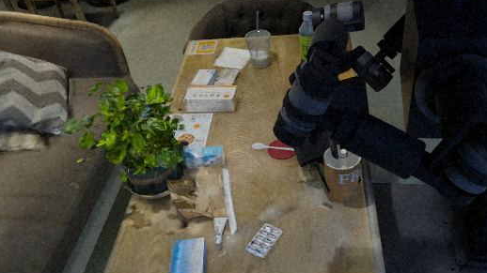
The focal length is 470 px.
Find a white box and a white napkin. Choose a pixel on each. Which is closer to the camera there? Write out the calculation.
White box: pixel (226, 101), depth ≈ 147.2 cm
White napkin: pixel (233, 56), depth ≈ 174.4 cm
Comparison: 147.2 < 174.4
Closer to the camera: white box
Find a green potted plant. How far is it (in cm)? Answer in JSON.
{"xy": [155, 142], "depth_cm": 116.8}
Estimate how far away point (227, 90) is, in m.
1.498
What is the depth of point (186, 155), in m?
1.300
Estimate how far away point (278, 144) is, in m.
1.360
